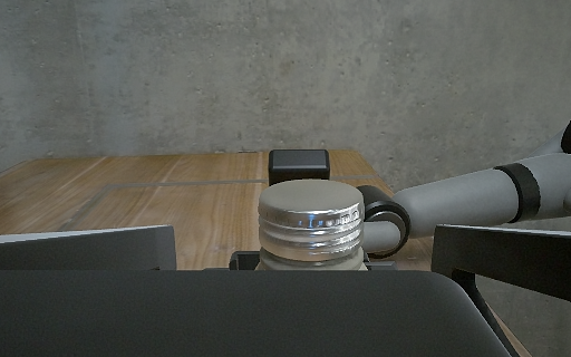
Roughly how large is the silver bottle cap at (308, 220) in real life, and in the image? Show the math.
Real span ≈ 3.7 cm
Endpoints: (257, 220), (363, 220)
Span in the image = 363 − 257 = 106 px
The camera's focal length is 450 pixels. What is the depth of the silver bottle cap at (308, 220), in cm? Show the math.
Distance = focal length × real span / span in the image = 450 × 3.7 / 106 = 15.7 cm
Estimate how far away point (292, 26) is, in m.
0.952
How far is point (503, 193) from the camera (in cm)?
45.9
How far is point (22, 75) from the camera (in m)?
0.954
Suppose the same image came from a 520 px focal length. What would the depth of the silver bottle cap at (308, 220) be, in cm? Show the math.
Distance = focal length × real span / span in the image = 520 × 3.7 / 106 = 18.2 cm
